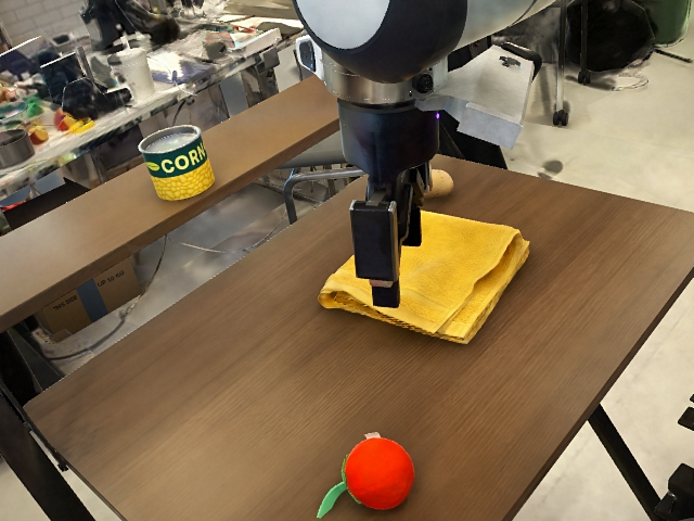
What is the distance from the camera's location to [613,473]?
51.76 inches

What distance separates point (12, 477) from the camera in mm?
1561

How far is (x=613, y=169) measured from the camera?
2.269 meters

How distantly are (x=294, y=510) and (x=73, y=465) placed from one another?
216mm

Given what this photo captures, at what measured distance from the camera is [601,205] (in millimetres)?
800

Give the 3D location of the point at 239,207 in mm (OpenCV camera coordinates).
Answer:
(-394, -192, 2477)

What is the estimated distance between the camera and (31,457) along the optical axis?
653 millimetres

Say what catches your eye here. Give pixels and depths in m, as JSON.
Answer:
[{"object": "red plushie", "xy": [393, 470], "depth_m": 0.488}]

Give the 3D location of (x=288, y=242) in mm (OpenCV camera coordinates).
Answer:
(-72, -22, 848)

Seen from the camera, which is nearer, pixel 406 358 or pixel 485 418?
pixel 485 418

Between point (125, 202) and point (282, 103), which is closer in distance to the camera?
point (125, 202)

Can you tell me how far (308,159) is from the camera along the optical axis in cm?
159.4

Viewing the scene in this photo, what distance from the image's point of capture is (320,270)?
78.6 cm

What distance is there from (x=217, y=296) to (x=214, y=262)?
4.742ft

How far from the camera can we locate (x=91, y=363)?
71.6 centimetres

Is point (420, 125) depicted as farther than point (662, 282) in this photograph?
No

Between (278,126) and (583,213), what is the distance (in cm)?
37.8

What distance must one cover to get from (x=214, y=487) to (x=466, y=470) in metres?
0.205
